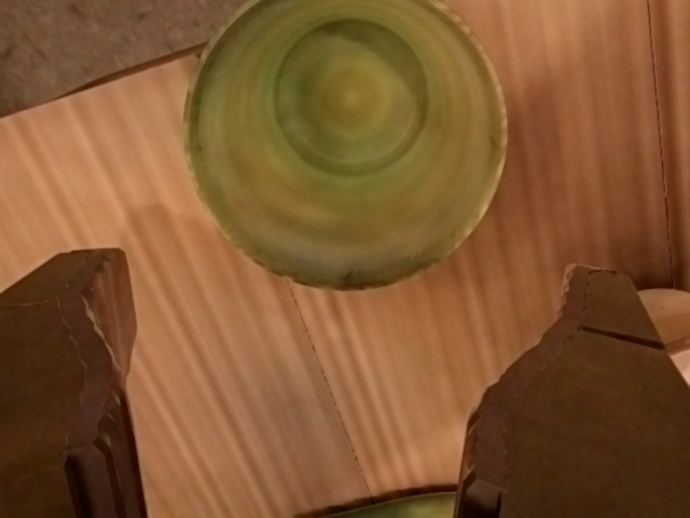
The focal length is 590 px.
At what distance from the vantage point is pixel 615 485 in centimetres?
6.1

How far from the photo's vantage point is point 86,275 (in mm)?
112

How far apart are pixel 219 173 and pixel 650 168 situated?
0.156 metres

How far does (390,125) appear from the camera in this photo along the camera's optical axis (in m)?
0.207

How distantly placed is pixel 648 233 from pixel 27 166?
0.237 metres

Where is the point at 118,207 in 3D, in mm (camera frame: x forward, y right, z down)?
(228, -88, -20)

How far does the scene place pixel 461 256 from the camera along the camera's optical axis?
0.760ft

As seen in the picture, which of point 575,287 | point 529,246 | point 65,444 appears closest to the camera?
point 65,444

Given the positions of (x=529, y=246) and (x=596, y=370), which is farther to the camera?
(x=529, y=246)

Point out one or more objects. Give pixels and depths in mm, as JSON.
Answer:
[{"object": "green cup", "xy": [281, 166], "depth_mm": 195}]

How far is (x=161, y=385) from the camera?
0.264 meters

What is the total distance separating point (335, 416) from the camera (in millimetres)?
268

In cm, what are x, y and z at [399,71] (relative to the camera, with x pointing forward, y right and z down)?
(19.9, 1.8, -6.3)

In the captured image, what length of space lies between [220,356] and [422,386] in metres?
0.089

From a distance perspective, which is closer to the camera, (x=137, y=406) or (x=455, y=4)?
(x=455, y=4)

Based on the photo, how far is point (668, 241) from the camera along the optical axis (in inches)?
8.90

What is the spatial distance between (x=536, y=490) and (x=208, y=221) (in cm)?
18.7

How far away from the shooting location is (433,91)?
0.190m
